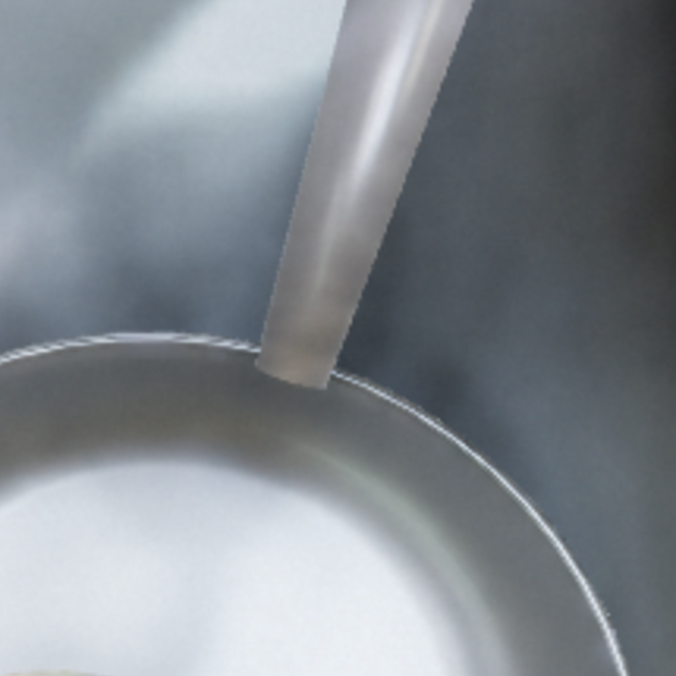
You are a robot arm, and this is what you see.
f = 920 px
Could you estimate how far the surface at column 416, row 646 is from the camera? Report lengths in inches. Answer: Relative to the camera, the surface at column 416, row 646 sits at a depth of 10.6 in.
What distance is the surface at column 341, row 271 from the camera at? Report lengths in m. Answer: The surface at column 341, row 271 lies at roughly 0.210 m from the camera.
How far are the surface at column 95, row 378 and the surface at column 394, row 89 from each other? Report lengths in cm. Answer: The surface at column 394, row 89 lies at a distance from the surface at column 95, row 378 of about 10.1 cm.
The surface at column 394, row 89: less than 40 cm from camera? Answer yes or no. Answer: yes
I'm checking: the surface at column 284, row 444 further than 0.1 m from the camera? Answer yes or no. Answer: yes
